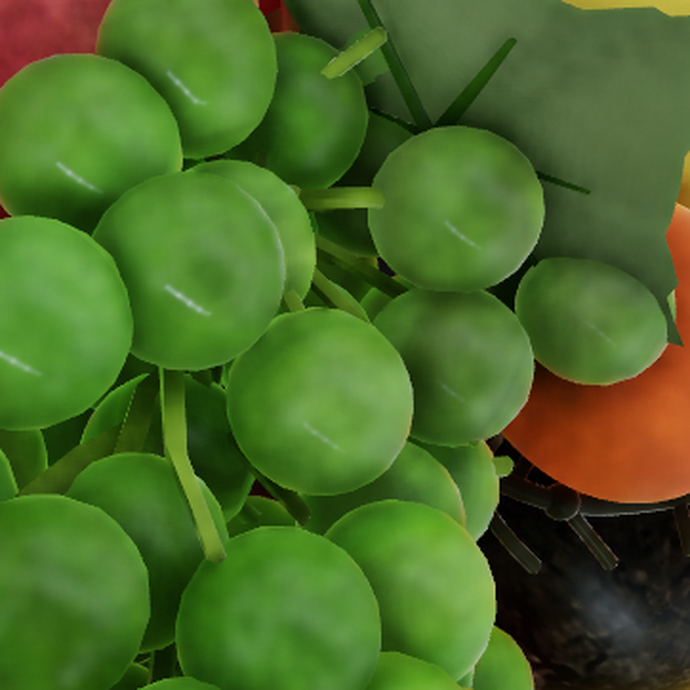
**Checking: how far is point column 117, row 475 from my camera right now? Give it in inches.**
Around 4.2in

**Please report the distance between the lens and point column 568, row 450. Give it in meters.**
Around 0.160m

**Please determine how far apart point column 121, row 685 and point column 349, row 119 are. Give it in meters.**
Around 0.057m

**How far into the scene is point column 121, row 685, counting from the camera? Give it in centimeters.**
Around 11.9cm

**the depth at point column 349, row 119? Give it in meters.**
Around 0.128m

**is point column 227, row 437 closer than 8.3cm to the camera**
Nope

